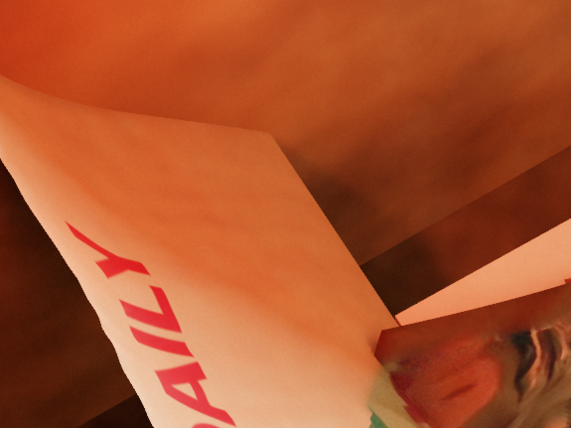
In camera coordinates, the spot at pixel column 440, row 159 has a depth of 2.98 m.
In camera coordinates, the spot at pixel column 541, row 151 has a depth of 3.21 m.
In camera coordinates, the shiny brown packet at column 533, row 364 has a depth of 2.26 m.
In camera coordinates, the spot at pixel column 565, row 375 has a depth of 2.27 m.
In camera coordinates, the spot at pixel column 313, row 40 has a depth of 2.36 m.
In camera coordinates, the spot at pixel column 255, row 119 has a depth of 2.47 m.
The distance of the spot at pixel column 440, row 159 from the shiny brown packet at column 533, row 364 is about 0.80 m.
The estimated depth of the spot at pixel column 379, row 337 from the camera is 2.25 m.
